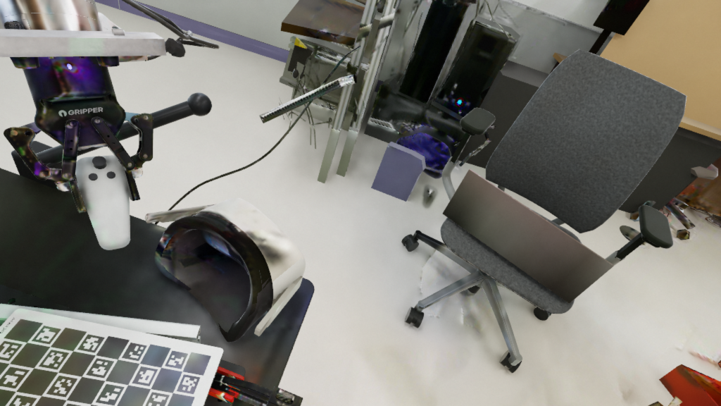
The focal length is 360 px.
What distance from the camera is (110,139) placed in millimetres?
422

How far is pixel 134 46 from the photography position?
14.14 inches

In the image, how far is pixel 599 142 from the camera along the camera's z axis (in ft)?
4.233

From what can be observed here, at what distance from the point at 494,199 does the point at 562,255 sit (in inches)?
10.13

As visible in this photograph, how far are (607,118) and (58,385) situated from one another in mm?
1550

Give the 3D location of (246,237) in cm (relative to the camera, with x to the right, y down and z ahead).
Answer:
(-14.2, 4.4, 45.1)

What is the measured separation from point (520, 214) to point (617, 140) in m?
0.492

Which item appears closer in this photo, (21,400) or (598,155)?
(21,400)

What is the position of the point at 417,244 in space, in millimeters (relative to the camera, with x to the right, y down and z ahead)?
(267, 194, 1700)

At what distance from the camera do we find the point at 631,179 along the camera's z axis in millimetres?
1250

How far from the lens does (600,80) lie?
4.153ft

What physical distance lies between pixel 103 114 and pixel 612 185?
4.869 feet

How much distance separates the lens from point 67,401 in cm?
31.0

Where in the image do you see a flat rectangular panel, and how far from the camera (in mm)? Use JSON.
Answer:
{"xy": [515, 230], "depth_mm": 1158}

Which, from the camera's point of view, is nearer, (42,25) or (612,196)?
(42,25)

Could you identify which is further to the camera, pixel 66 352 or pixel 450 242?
pixel 450 242

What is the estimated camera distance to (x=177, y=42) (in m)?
0.362

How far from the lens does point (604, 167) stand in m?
1.296

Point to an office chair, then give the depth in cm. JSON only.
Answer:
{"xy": [565, 167], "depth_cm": 136.5}

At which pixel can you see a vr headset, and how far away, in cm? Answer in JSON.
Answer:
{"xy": [241, 244], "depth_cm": 43.8}

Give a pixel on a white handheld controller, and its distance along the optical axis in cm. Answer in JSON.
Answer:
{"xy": [110, 188], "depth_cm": 43.9}
